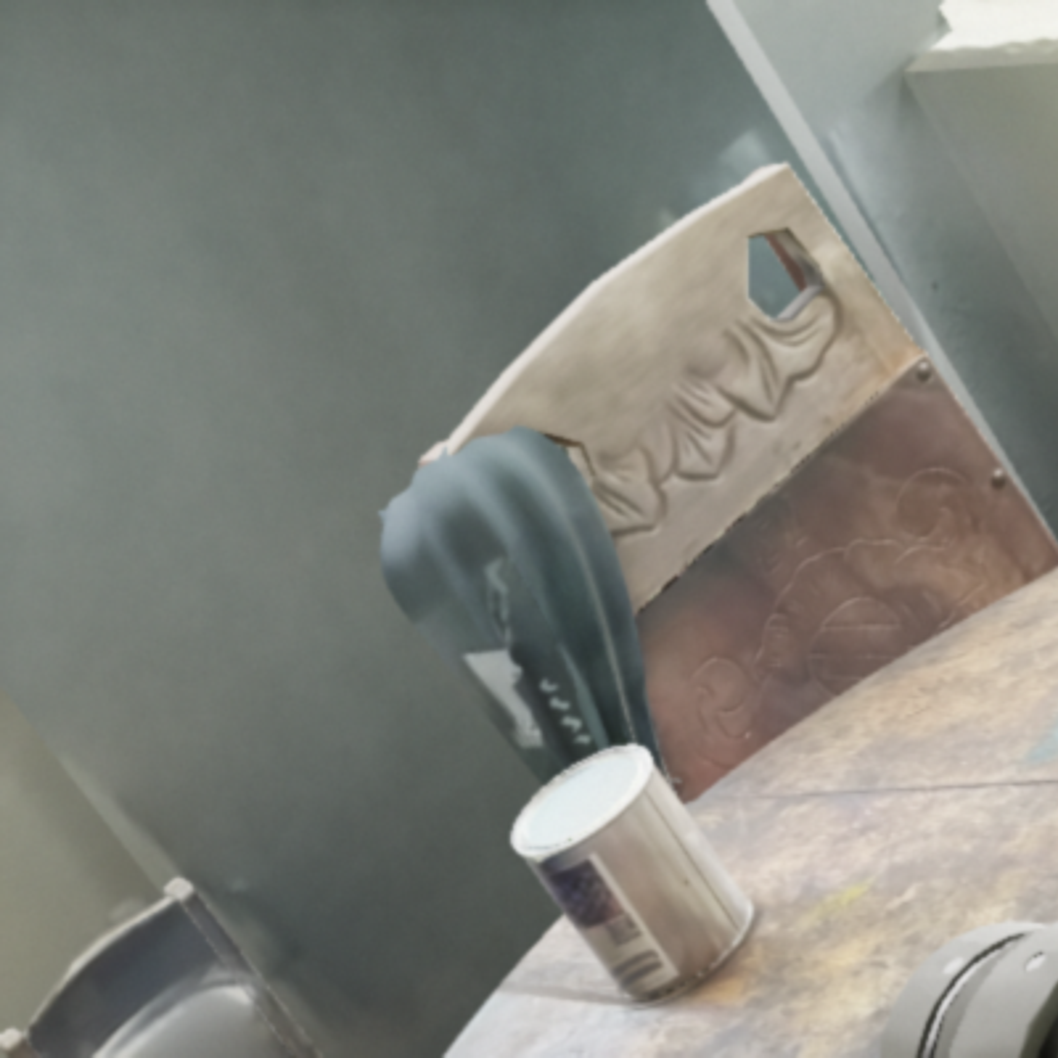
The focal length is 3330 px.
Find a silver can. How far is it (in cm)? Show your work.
Position in the image: (654, 945)
Edges: (568, 919), (697, 830)
Apparent size = sqrt((697 - 568)^2 + (919 - 830)^2) = 157 px
Physical size ≈ 9.8 cm
Distance from the camera = focal length * physical size / apparent size = 3330 * 9.8 / 157 = 207.9 cm
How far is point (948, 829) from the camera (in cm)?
208.6
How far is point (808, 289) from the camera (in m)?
2.551
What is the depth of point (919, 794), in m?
2.143
